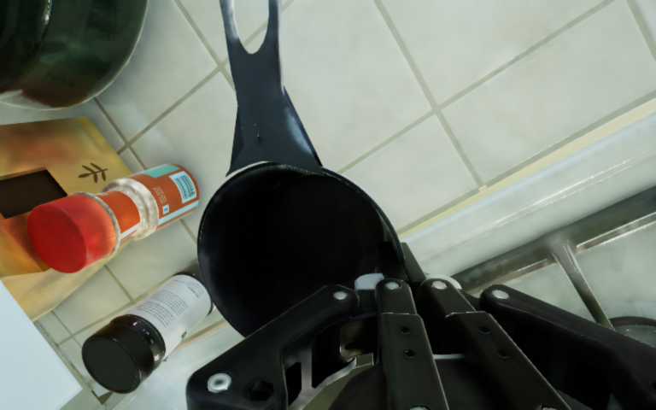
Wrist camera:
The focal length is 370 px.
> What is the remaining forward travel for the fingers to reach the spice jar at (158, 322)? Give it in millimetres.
Approx. 67 millimeters
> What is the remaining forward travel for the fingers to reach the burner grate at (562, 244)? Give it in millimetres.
Approx. 59 millimeters
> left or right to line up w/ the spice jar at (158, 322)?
Left
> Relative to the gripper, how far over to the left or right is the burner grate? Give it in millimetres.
121 millimeters to the right
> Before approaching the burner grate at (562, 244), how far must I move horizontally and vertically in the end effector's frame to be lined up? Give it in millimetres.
121 millimeters to the right and 20 millimeters down
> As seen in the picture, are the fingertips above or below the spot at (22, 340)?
Above
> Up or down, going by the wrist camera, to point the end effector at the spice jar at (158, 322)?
Down
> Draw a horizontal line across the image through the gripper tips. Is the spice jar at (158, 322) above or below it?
Below
